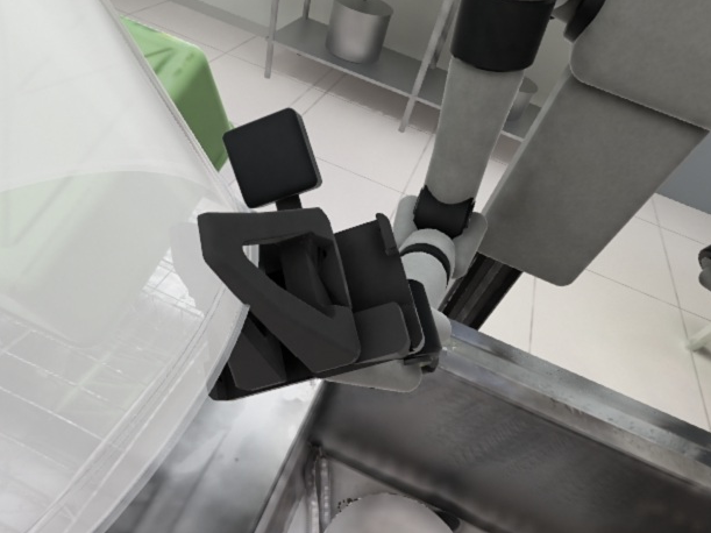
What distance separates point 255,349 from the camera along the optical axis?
15.5 cm

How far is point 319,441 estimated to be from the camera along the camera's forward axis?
0.71 m

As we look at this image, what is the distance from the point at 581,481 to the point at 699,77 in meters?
0.48

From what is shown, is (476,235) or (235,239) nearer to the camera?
(235,239)

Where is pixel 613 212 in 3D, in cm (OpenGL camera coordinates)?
(33.7, 6.8, -61.0)

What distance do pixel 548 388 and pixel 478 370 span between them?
0.294 ft

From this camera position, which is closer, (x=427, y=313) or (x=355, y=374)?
(x=355, y=374)

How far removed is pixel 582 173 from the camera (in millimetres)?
594

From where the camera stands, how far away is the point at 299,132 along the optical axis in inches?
9.12

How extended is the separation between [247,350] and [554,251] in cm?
61.5

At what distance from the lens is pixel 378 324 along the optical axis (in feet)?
0.59

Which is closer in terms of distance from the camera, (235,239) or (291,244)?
(235,239)

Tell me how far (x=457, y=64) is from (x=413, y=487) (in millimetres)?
603

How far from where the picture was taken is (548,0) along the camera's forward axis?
0.43 m

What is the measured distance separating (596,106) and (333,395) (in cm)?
48.9

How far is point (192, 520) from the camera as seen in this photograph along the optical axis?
35.8 cm

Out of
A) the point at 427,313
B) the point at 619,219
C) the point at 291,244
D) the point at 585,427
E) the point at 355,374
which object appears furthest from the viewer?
the point at 619,219

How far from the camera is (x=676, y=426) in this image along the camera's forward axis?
0.56m

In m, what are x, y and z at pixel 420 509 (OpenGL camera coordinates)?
(0.097, -0.367, -0.654)

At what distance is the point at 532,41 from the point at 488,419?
424 millimetres

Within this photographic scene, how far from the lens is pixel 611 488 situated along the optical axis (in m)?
0.57

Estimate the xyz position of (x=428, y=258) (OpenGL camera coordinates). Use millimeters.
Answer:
(74, 6, -465)

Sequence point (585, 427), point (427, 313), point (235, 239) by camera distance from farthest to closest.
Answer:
point (585, 427), point (427, 313), point (235, 239)
